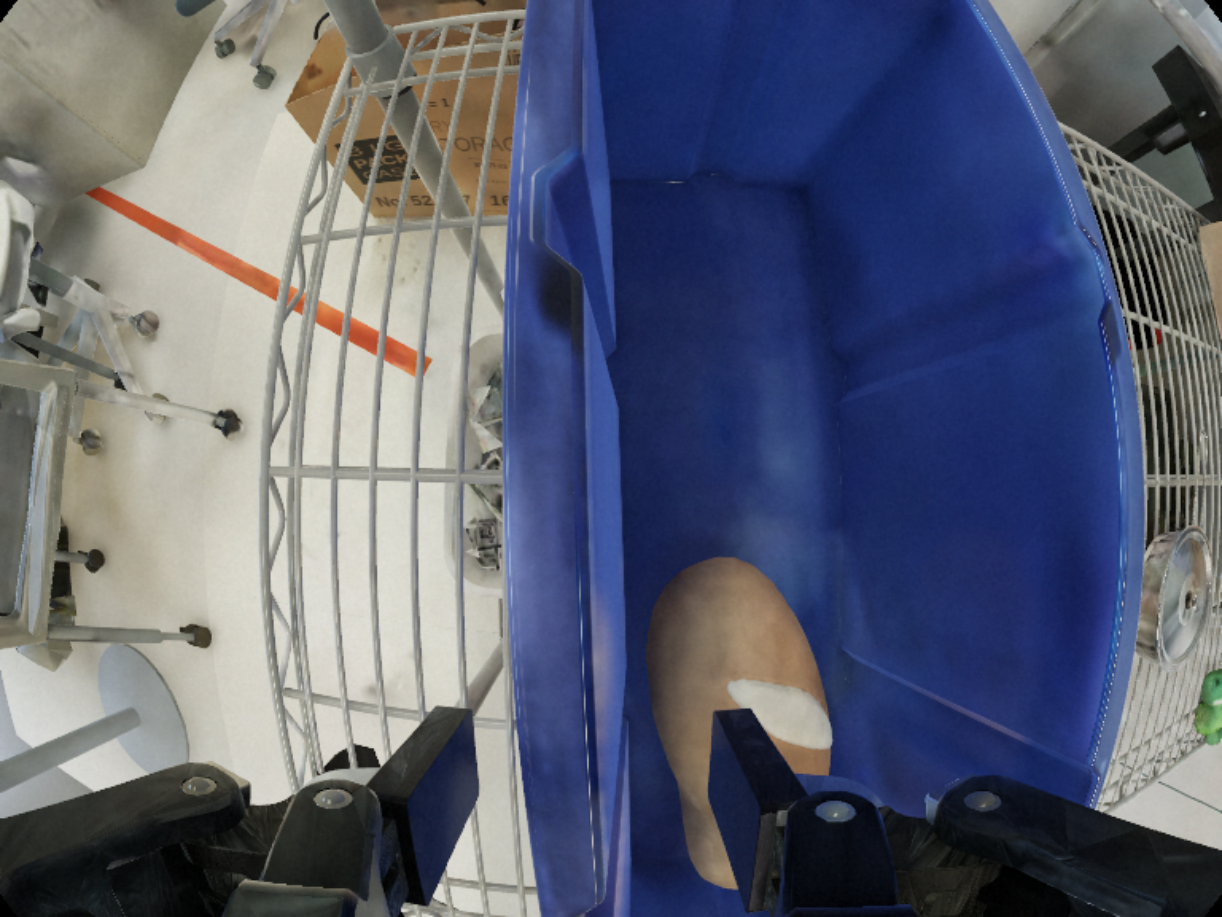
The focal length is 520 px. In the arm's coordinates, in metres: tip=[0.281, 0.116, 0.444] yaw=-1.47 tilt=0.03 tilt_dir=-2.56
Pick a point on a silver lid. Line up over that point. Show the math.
Silver lid: pixel (1176, 613)
Going straight down, the gripper lands at: (601, 539)
Error right in the image ≈ 0.365 m
Error up in the image ≈ -0.036 m
Image right, in the arm's axes = (cos(yaw), sin(yaw)) = (cos(-1.47), sin(-1.47)) = (0.101, -0.995)
Image up, in the arm's axes = (-sin(yaw), cos(yaw)) = (0.995, 0.101)
Move = error right × image right + error up × image up = 0.365 × (0.101, -0.995) + (-0.036) × (0.995, 0.101) = (0.001, -0.367) m
Target = tip + move = (0.281, 0.116) + (0.001, -0.367) = (0.282, -0.251) m
Distance to move = √(0.001² + (-0.367)²) = 0.367 m
Lined up before moving (within 0.02 m)? 0.367 ≥ 0.02, so no
